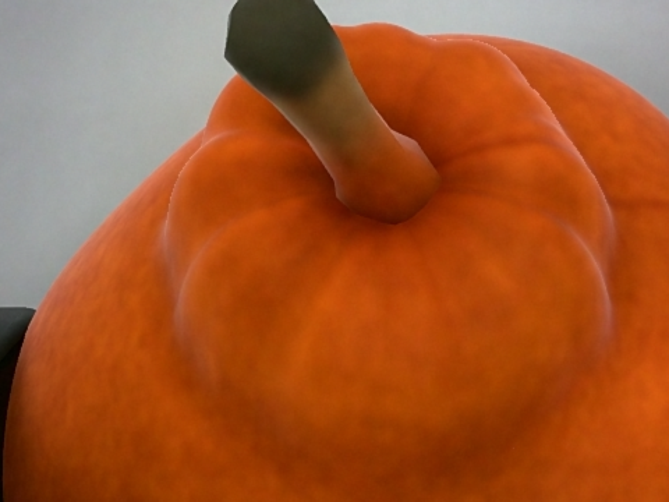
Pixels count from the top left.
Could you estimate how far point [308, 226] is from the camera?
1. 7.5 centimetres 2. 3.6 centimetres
1.
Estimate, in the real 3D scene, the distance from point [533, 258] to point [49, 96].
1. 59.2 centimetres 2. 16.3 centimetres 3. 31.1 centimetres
2.
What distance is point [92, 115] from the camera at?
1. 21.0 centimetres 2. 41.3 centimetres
1.
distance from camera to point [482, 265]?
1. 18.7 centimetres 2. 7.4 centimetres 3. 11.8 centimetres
2.
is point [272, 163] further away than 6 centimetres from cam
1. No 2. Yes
2.
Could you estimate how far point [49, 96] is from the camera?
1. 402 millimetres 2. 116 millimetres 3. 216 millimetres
3.
